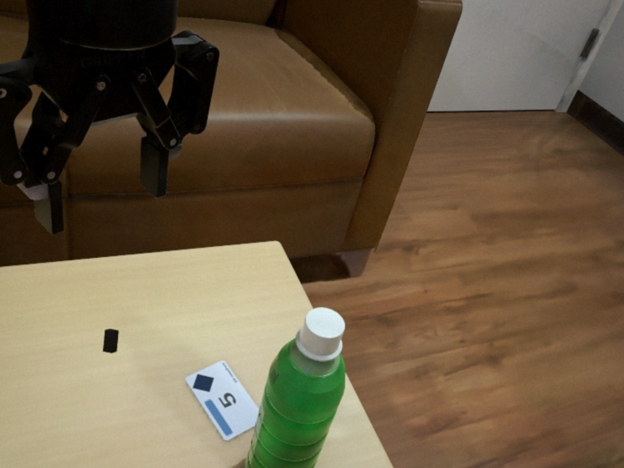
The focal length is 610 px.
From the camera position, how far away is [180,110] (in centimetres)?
39.8

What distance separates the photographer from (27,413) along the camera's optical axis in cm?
57.3

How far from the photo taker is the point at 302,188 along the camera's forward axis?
1230 millimetres

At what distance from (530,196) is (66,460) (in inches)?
68.36

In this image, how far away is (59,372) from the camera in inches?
24.19

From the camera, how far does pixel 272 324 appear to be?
72.2 cm

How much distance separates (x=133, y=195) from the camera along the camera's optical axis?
3.563 feet

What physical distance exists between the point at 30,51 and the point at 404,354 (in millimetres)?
1141

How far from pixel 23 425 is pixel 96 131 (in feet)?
1.794

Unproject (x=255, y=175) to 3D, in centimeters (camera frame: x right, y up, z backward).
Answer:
(-10.5, 11.0, -114.2)

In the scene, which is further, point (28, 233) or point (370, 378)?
point (370, 378)

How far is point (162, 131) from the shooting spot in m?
0.374

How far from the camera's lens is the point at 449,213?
5.908 ft

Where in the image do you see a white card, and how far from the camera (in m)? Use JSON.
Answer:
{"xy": [229, 419], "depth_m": 0.609}

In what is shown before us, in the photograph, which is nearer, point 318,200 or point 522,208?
point 318,200

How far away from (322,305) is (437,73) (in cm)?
56.9

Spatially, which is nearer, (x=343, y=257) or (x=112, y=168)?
(x=112, y=168)

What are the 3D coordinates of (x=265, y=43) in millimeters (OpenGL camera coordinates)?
(-105, 427, -1371)
